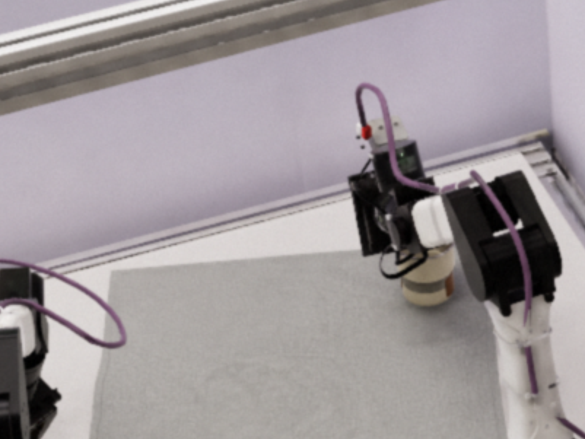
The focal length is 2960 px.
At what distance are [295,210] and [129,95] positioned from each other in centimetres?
30.0

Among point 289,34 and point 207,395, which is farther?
point 207,395

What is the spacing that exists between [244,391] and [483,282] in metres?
0.572

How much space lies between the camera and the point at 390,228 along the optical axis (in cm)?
340.2

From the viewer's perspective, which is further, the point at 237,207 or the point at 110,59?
the point at 237,207

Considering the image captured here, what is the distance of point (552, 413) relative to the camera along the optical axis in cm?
321.4

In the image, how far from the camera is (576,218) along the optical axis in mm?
3868

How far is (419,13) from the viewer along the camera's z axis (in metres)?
3.831

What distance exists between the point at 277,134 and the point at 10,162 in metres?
0.356

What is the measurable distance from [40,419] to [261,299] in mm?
459

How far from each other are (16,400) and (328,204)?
0.980 metres

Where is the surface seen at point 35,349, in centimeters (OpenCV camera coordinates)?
(-27.9, 14.1, 322.9)

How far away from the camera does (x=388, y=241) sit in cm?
355.4

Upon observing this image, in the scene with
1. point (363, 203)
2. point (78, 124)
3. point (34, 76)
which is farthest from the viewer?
point (78, 124)

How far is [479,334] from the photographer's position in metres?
3.658

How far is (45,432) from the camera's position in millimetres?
3591

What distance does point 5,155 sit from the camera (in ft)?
12.360

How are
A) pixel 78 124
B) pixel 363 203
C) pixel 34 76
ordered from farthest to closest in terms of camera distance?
pixel 78 124 → pixel 363 203 → pixel 34 76

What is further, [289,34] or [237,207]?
[237,207]

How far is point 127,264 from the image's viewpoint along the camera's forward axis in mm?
3840

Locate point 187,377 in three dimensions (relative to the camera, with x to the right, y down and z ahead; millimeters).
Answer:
(-129, 194, 3647)

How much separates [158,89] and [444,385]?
1.788 feet

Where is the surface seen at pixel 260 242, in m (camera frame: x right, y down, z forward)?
(-0.042, 0.030, 3.850)
